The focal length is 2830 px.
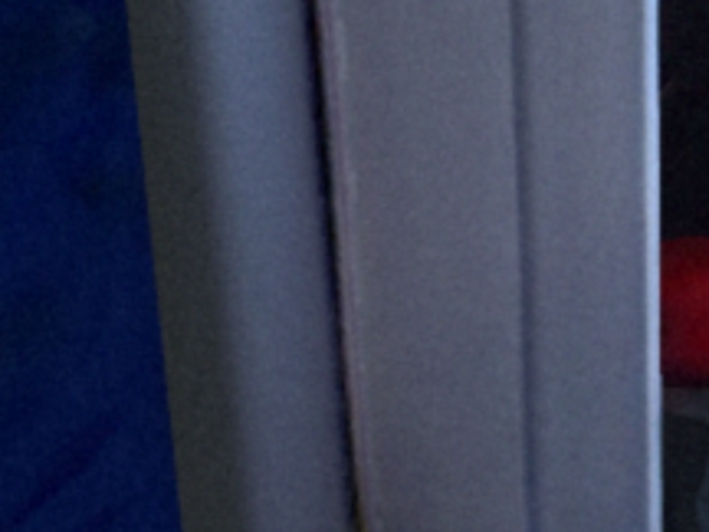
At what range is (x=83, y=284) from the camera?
7.96 inches

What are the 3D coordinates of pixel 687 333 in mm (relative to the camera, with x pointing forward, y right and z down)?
(468, 55, 11)

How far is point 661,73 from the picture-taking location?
0.637m

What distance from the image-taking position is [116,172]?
20.1cm

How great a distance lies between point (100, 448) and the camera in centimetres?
20.9

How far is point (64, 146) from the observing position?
0.644 ft

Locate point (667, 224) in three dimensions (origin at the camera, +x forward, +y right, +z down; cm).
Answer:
(59.6, 6.6, -0.9)

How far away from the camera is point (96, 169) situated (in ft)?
0.655

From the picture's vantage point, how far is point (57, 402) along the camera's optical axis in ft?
0.669

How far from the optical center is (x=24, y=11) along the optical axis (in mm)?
190

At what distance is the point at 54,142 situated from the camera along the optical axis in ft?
0.641
